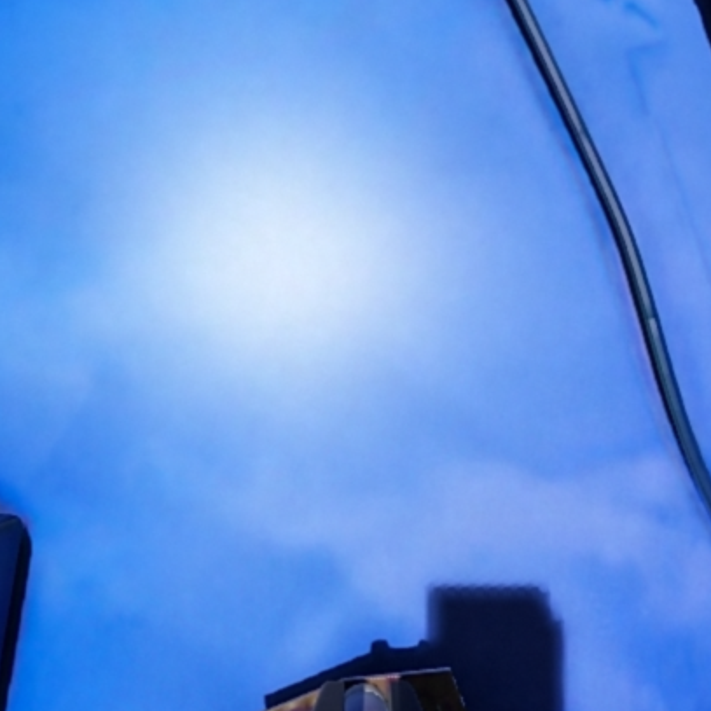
The straight-line distance between the dark grey cable located at (696,467) and the spot at pixel (519,537) is 4.3 cm.
The dark grey cable located at (696,467) has a depth from the camera of 17.3 cm.
The image puts the spot at pixel (124,4) at a depth of 18.4 cm.
Seen from the camera, the spot at pixel (685,100) lies at a depth of 18.1 cm.
The camera is separated from the spot at pixel (676,200) by 18.0 cm.
The range from the camera to the spot at pixel (261,212) is 18.2 cm.
The spot at pixel (519,537) appears at a camera distance of 17.8 cm.
Along the camera's viewing axis, the spot at pixel (551,402) is 17.9 cm out.
